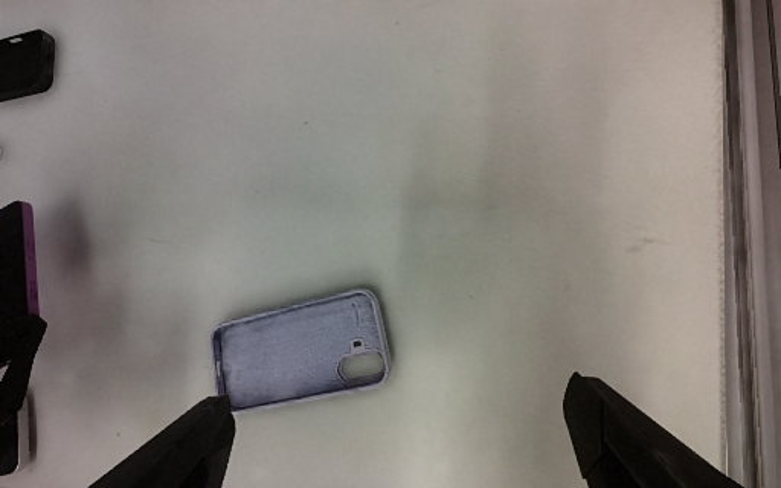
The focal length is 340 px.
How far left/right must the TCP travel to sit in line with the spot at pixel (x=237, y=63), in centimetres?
16cm left
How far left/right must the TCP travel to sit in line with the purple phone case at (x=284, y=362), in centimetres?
9cm left
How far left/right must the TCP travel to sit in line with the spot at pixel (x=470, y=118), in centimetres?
6cm right
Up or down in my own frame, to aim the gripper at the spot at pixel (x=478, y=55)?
up
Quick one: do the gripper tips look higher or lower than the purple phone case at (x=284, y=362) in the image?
lower
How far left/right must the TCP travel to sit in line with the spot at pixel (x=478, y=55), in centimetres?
7cm right
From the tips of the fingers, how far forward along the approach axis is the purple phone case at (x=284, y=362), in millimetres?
146mm
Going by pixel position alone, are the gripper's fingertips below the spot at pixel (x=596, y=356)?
yes
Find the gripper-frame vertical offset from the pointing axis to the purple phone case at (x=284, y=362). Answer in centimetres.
12cm down
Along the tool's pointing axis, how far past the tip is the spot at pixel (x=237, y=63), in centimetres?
32cm
